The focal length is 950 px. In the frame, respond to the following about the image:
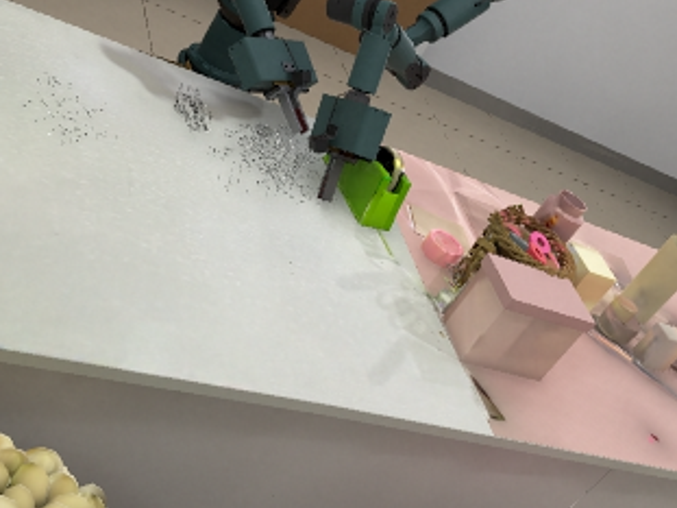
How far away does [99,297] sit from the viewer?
103.5cm

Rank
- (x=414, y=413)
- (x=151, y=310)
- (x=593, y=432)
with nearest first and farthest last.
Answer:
1. (x=151, y=310)
2. (x=414, y=413)
3. (x=593, y=432)

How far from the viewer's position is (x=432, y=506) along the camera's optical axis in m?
1.32

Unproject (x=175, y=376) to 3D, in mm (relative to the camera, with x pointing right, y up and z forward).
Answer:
(-170, -128, 1003)

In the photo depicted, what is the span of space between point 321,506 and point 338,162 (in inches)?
20.11

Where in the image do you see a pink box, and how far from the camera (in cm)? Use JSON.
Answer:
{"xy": [493, 347], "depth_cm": 131.5}

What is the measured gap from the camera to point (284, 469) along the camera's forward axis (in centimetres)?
117.9

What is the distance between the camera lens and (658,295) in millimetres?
1719

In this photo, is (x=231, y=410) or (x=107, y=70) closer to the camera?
(x=231, y=410)

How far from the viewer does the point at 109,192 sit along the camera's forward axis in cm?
119.1

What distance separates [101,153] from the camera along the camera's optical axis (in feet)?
4.09

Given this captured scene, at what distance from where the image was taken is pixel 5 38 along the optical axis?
1340mm

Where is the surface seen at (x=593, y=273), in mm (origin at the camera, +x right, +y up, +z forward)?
(396, -30, 1446)

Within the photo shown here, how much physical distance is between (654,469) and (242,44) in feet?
2.96

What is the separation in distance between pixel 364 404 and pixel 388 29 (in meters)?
0.60

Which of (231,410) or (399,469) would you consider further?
(399,469)

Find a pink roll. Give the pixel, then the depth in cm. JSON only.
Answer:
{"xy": [442, 247], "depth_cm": 149.2}

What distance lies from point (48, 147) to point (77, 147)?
0.135 feet

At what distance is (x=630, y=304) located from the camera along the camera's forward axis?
163.3 centimetres
